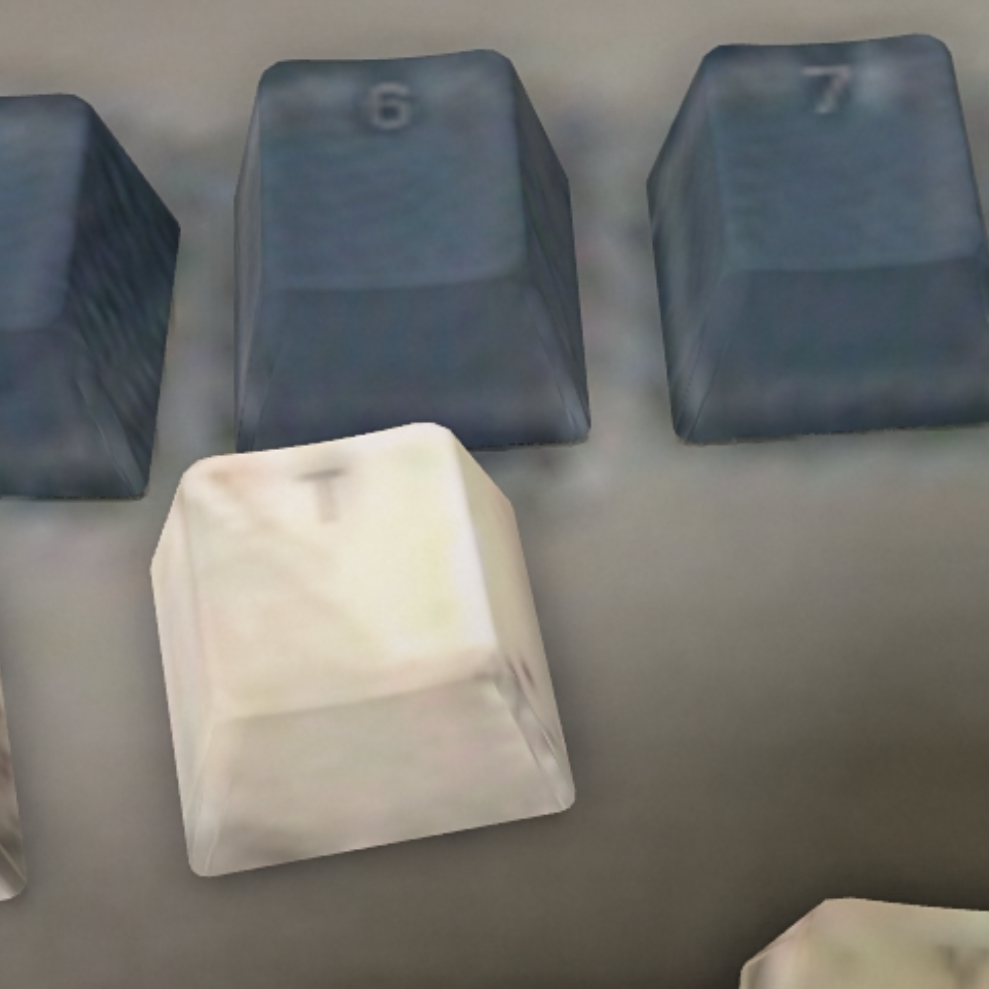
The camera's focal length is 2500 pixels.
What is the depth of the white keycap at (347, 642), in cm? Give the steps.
Actual size ≈ 1.9 cm
Edge pixels: (311, 445), (385, 845)
Apparent size = sqrt((385 - 311)^2 + (845 - 445)^2) = 407 px
Depth = focal length * actual size / apparent size = 2500 * 1.9 / 407 = 11.7 cm
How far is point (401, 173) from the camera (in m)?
0.124
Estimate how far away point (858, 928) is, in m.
0.101
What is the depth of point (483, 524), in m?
0.118
